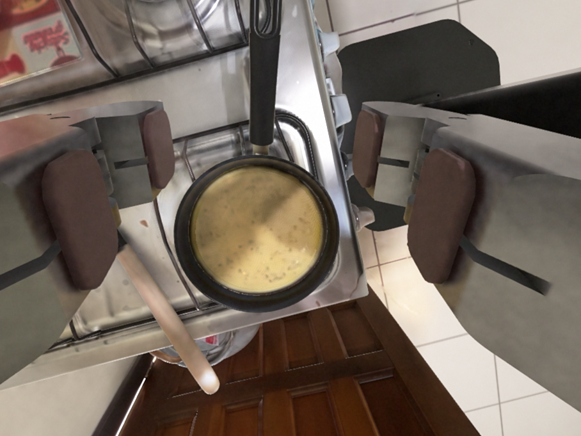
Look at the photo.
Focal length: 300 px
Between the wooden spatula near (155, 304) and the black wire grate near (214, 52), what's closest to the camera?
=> the black wire grate
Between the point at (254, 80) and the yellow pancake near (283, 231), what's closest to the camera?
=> the point at (254, 80)
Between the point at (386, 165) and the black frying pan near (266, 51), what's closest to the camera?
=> the point at (386, 165)
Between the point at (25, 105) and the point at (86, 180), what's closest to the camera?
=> the point at (86, 180)
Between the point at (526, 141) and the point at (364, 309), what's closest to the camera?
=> the point at (526, 141)
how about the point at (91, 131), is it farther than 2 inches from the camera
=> yes
